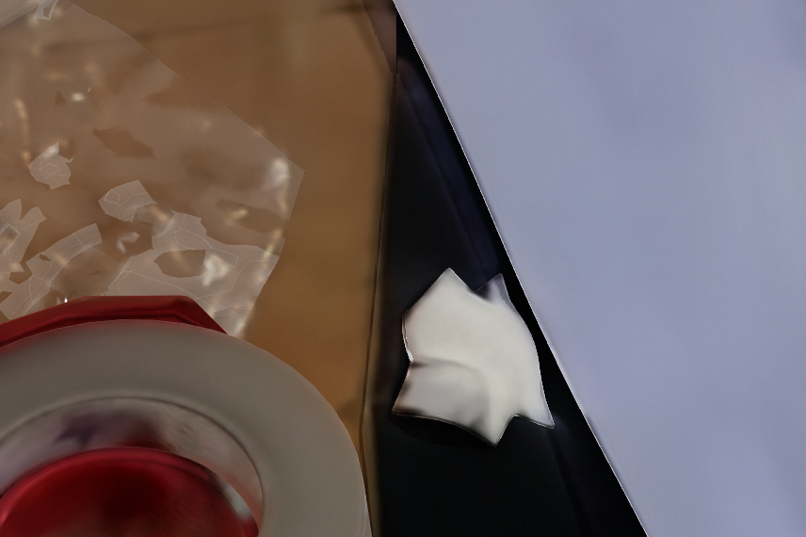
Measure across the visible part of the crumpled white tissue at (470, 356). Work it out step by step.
Real span ≈ 3.7 cm
Edges: (406, 349), (539, 364)
Apparent span = sqrt((539 - 406)^2 + (364 - 349)^2) = 134 px
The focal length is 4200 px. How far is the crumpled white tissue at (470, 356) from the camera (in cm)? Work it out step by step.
Depth = focal length * real span / apparent span = 4200 * 3.7 / 134 = 116.0 cm
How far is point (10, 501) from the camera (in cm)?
106.3
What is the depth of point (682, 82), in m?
1.193
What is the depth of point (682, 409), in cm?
111.6
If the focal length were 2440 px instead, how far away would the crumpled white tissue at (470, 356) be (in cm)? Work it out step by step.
Depth = focal length * real span / apparent span = 2440 * 3.7 / 134 = 67.4 cm
